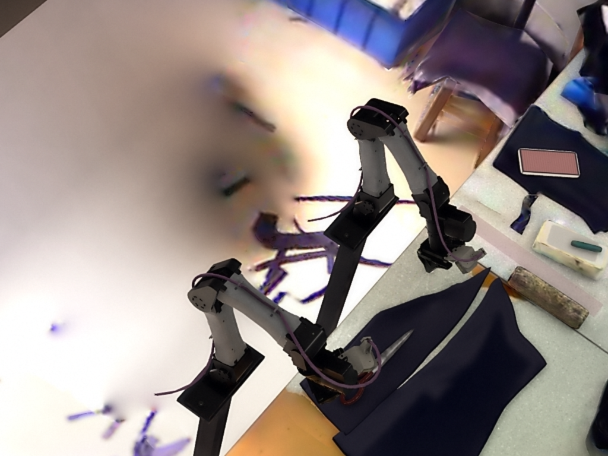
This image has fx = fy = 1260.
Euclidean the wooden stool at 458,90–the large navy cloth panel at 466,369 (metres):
1.43
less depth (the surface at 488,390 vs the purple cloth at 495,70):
surface at 488,390
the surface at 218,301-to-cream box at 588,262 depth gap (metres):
0.57
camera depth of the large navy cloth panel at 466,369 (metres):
3.15
